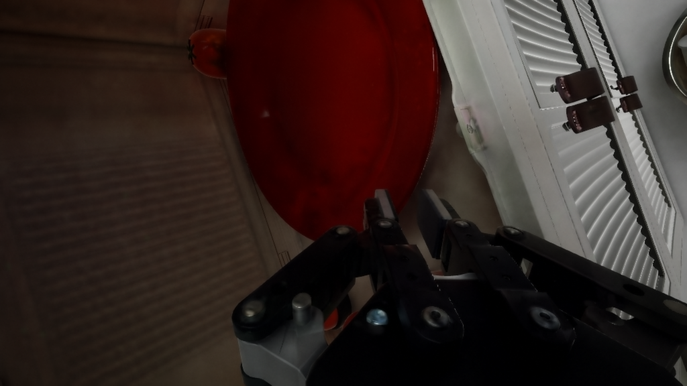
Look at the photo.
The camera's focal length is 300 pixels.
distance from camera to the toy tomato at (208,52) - 310 mm.
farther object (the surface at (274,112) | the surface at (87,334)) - The surface at (274,112).
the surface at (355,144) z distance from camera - 249 mm.
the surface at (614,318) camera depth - 87 mm.
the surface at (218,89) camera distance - 364 mm.
